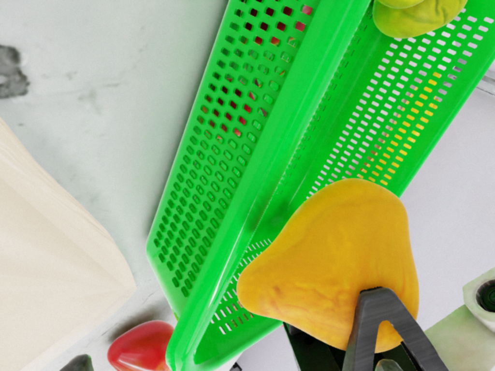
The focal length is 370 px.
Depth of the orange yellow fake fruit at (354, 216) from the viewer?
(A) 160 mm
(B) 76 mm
A
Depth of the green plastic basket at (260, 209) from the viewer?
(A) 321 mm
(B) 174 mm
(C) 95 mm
B
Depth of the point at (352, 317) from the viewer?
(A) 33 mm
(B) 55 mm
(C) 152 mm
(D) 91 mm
C
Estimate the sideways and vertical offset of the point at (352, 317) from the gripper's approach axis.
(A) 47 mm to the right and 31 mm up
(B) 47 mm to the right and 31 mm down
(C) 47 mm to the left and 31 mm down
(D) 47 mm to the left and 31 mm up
B
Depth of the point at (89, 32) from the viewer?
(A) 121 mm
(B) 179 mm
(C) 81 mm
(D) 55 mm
B
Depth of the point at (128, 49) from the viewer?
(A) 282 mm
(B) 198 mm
B
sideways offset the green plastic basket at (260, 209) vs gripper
10 mm to the right
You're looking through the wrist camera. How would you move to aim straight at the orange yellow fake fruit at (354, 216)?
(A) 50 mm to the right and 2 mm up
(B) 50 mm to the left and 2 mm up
A
